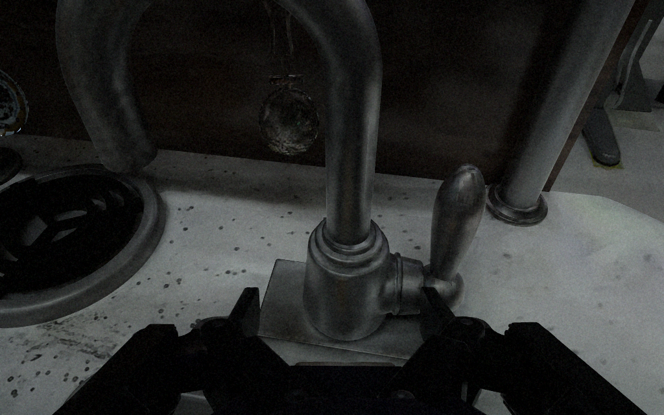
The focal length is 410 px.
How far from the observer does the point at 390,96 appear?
278 mm

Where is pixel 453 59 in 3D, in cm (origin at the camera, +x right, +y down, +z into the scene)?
(7.6, -9.2, 25.4)

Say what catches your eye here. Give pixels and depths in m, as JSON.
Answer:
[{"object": "hanging utensil", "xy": [297, 114], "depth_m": 0.244}, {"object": "tap spout", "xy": [351, 84], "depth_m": 0.124}, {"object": "tap lever", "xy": [456, 199], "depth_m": 0.164}]

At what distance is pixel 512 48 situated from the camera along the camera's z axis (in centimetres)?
24.3

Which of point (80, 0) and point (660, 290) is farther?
point (660, 290)

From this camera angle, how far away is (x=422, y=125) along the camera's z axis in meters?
0.289

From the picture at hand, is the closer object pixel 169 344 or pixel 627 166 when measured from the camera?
pixel 169 344

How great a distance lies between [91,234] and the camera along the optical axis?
256mm

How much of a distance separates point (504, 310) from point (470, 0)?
17.8 centimetres

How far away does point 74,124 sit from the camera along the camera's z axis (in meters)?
0.343

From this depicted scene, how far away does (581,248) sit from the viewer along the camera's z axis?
10.73 inches

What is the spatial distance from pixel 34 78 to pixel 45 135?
0.059 metres

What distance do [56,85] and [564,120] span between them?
362 millimetres

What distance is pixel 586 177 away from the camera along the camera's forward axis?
119.8cm

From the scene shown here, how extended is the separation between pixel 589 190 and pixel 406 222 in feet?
3.613

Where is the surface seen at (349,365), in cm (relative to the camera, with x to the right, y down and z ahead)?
(0.5, 4.7, 12.2)

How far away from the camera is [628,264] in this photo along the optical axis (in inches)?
10.38

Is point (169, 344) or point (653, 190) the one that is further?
point (653, 190)
